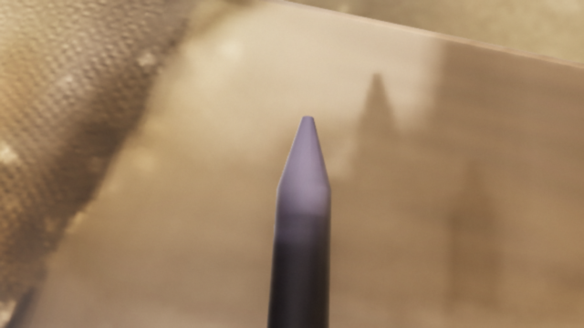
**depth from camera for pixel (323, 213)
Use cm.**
9.8 centimetres

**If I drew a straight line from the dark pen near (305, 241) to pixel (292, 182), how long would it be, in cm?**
1.0 centimetres

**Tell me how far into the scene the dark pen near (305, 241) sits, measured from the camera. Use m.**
0.096 metres

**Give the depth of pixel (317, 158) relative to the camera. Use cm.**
10.2 centimetres

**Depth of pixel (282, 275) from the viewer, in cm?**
9.6 centimetres

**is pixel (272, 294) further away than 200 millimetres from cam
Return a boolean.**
false

